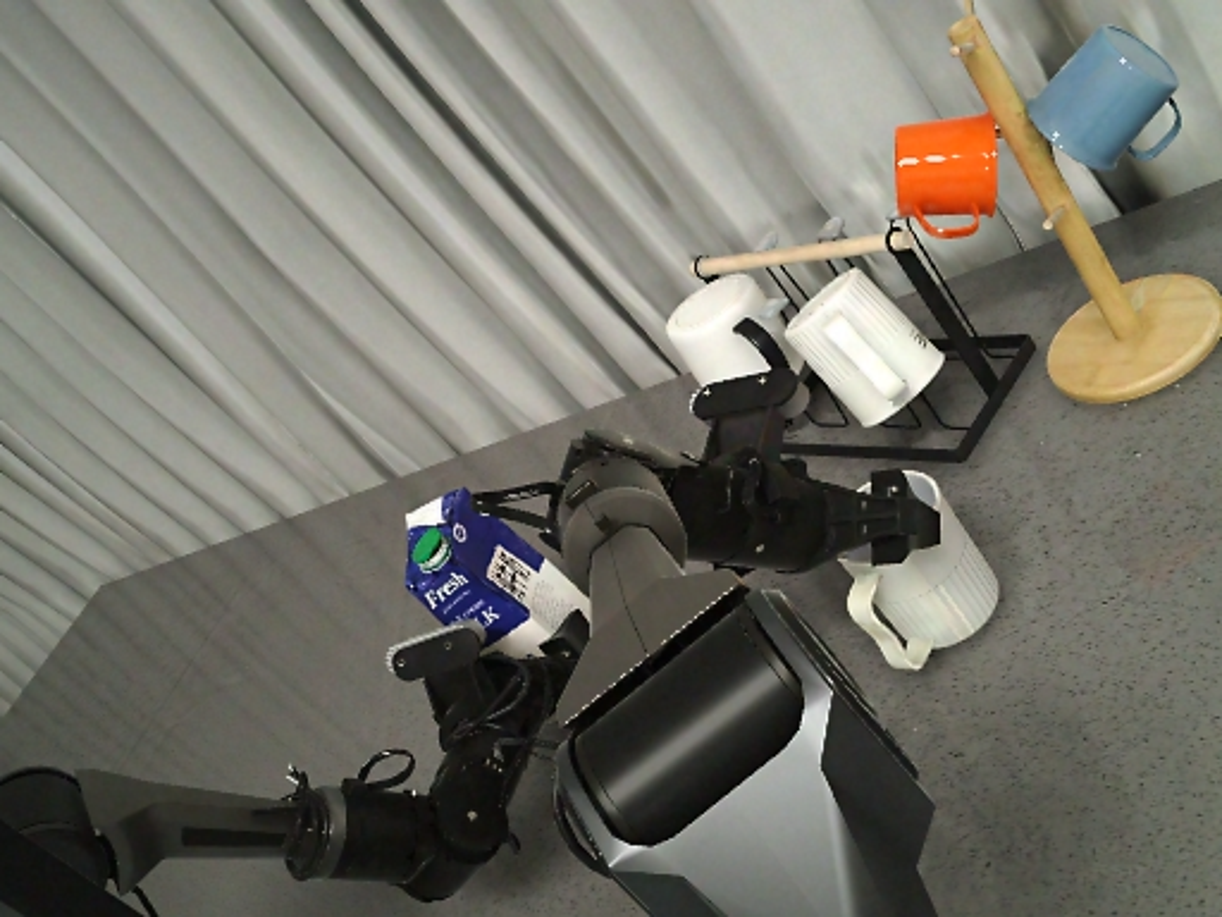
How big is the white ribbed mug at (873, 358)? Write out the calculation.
True size ≈ 10.9 cm
Opposite edges: (814, 297), (911, 398)
Size in the image = sqrt((911 - 814)^2 + (398 - 297)^2) = 140 px
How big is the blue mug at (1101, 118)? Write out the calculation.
True size ≈ 9.0 cm
Opposite edges: (1067, 154), (1162, 56)
Size in the image = sqrt((1162 - 1067)^2 + (154 - 56)^2) = 136 px
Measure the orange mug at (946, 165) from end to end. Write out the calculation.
True size ≈ 8.2 cm
Opposite edges: (946, 119), (946, 238)
Size in the image = 238 - 119 = 119 px
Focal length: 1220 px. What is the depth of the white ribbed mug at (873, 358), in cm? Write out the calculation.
Depth = focal length * true size / size in the image = 1220 * 10.9 / 140 = 95.0 cm
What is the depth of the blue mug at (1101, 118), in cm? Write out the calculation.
Depth = focal length * true size / size in the image = 1220 * 9.0 / 136 = 80.7 cm
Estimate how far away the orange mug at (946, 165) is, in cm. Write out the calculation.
Depth = focal length * true size / size in the image = 1220 * 8.2 / 119 = 84.1 cm
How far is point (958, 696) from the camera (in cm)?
78.8
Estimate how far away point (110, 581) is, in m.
2.136
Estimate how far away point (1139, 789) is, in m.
0.664
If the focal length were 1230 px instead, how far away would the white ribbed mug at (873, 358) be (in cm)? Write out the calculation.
Depth = focal length * true size / size in the image = 1230 * 10.9 / 140 = 95.8 cm
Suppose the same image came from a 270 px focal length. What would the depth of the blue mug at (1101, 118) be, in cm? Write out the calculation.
Depth = focal length * true size / size in the image = 270 * 9.0 / 136 = 17.9 cm
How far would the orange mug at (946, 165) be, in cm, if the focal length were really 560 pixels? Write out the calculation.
Depth = focal length * true size / size in the image = 560 * 8.2 / 119 = 38.6 cm
